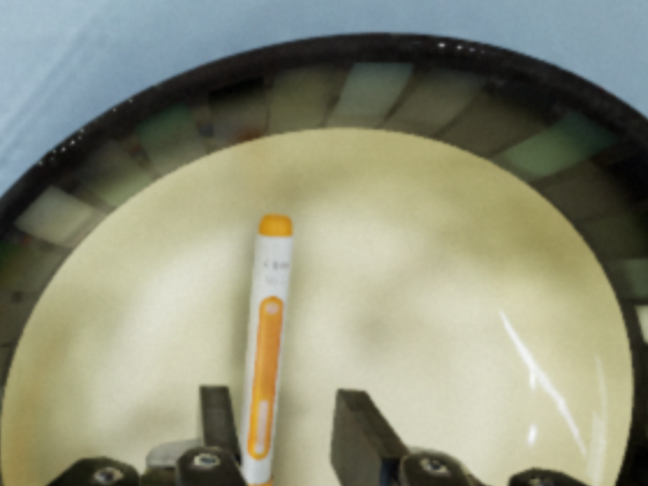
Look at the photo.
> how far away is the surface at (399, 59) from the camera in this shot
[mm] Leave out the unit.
130
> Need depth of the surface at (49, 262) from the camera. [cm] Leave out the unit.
13.6
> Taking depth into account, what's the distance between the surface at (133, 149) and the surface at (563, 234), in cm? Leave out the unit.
10.7
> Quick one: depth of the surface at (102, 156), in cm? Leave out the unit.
12.1
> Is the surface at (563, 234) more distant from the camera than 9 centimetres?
yes
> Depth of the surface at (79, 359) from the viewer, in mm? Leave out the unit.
165
